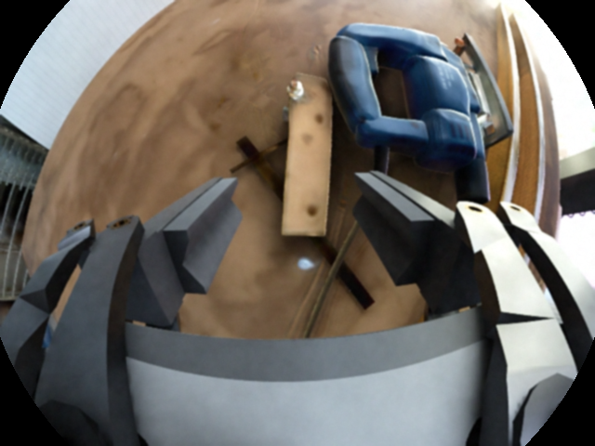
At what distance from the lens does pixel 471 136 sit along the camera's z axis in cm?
12.7

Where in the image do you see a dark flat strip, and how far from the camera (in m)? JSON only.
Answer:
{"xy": [353, 284], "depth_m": 0.177}

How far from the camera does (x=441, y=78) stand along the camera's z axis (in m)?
0.132

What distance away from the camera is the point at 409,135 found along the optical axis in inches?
5.74

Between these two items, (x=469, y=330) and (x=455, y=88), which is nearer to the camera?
(x=469, y=330)

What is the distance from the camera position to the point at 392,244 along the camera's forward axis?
0.066 m

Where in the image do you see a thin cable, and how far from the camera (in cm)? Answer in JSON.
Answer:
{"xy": [316, 313], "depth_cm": 16.3}

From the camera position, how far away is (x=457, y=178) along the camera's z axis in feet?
0.513

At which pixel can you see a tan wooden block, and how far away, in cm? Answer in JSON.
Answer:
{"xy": [307, 216], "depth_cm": 16.4}

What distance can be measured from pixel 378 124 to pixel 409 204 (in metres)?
0.118

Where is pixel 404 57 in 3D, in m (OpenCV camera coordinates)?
(0.110, -0.170, 0.160)

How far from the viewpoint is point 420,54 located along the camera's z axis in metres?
0.149

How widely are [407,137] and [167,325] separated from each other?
0.181 meters

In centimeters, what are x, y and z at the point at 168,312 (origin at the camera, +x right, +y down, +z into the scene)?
(-3.4, 2.4, 4.7)

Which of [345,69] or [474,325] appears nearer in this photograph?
[474,325]

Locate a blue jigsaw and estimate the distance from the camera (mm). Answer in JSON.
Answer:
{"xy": [450, 115], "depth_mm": 132}

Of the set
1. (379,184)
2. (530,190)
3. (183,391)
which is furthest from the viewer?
(530,190)

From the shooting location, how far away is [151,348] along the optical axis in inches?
0.72

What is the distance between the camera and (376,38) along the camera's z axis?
154 millimetres

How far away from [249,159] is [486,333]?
0.625 feet
